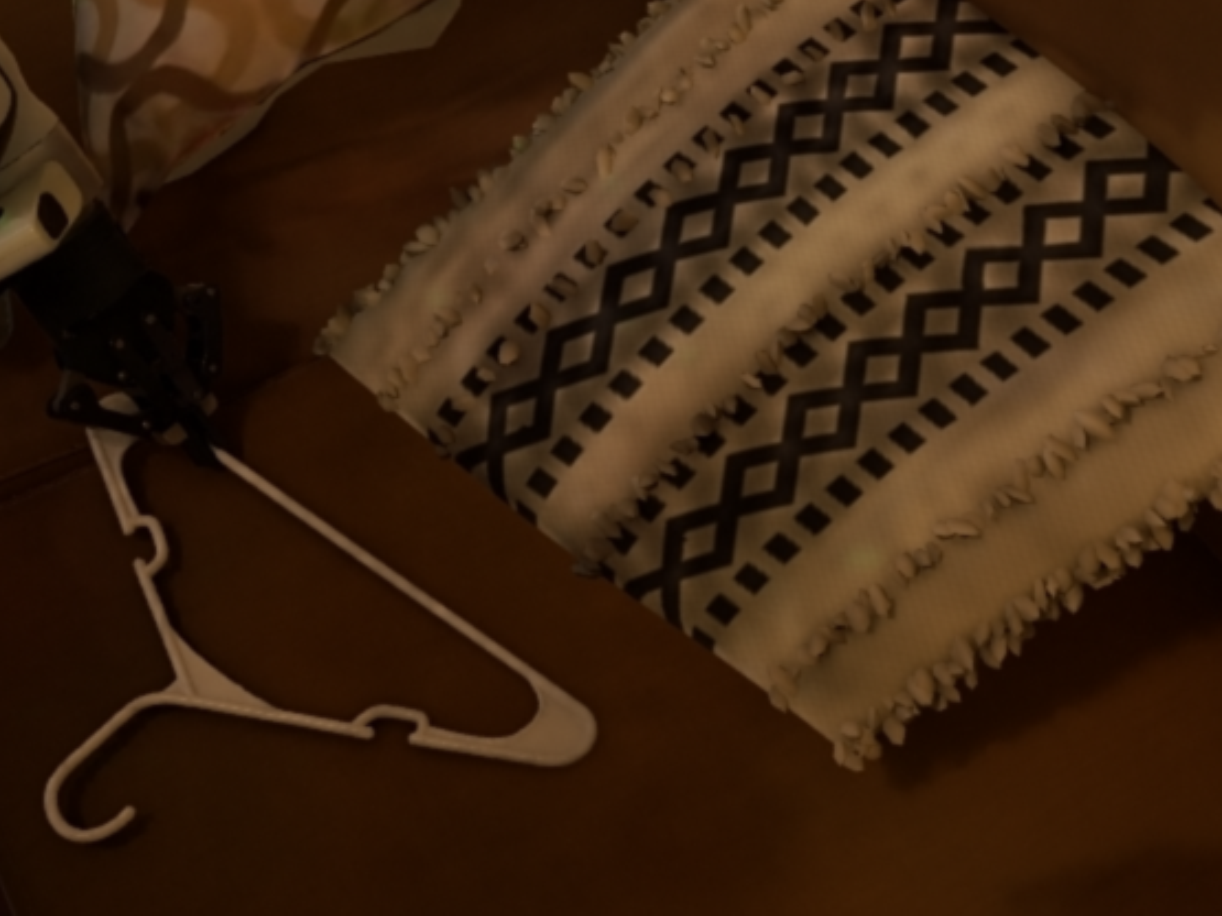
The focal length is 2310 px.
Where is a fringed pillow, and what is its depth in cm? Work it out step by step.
Position in the image: (879, 371)
Opposite edges: (620, 588), (1098, 96)
Apparent size = √((1098 - 620)² + (588 - 96)²) = 686 px
Actual size ≈ 38.8 cm
Depth = focal length × actual size / apparent size = 2310 × 38.8 / 686 = 130.7 cm
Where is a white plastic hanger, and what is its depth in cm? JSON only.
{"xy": [562, 740], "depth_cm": 133.8}
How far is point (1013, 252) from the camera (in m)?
1.29
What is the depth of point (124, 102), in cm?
152.8
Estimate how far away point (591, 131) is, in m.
1.39
